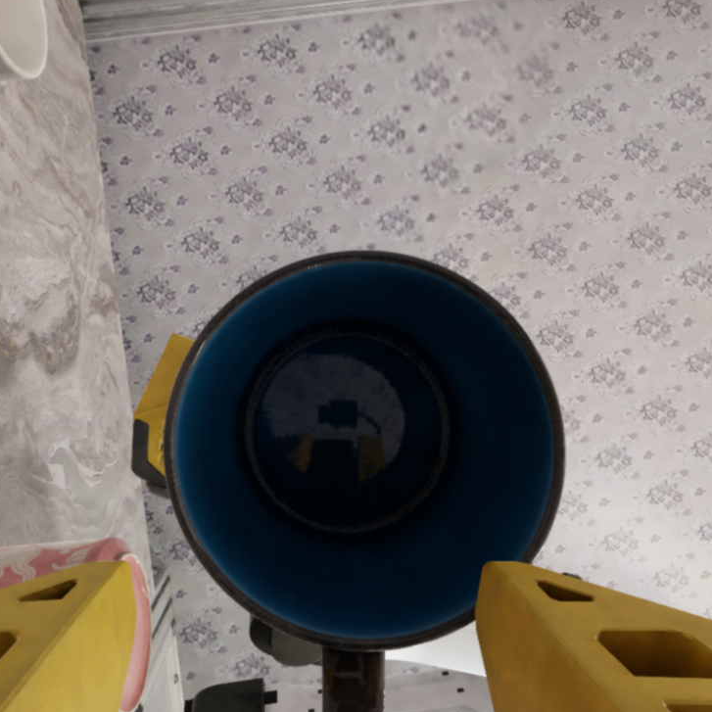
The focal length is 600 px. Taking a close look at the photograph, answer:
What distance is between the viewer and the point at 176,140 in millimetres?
767

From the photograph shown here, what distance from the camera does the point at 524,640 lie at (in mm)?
76

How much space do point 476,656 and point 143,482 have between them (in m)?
0.524

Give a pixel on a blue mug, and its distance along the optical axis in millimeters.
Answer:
(339,463), 210 millimeters

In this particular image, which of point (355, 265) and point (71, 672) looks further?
point (355, 265)

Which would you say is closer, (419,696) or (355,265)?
(355,265)

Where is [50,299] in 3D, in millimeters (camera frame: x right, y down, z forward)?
(-265, -49, 500)

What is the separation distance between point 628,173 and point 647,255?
10.9 cm

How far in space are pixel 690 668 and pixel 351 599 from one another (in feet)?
0.326

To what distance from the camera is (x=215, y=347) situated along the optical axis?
0.471 feet

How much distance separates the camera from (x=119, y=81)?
0.756 m

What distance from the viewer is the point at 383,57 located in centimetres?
78.6

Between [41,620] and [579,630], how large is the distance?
60 mm

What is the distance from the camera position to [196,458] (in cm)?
15.1

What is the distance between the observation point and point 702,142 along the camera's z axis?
0.831 metres

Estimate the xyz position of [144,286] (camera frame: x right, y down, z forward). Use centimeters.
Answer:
(-28.0, -9.1, 77.3)

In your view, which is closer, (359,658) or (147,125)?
(359,658)

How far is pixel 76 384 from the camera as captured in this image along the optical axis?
21.19 inches
